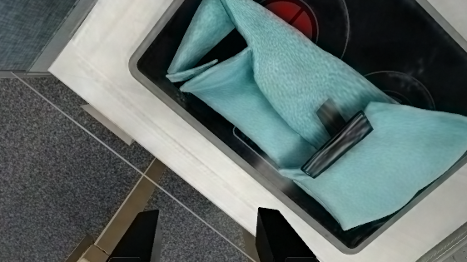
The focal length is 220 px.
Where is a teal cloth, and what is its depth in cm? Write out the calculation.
Position in the image: (285, 82)
Opposite edges: (176, 53), (431, 182)
Size in the image = √((431 − 176)² + (182 − 53)²) = 286 px
Physical size ≈ 21.0 cm
Depth = focal length × physical size ÷ size in the image = 220 × 21.0 ÷ 286 = 16.2 cm
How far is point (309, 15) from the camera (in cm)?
17.6
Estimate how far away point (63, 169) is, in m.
0.795
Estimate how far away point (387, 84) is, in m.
0.183
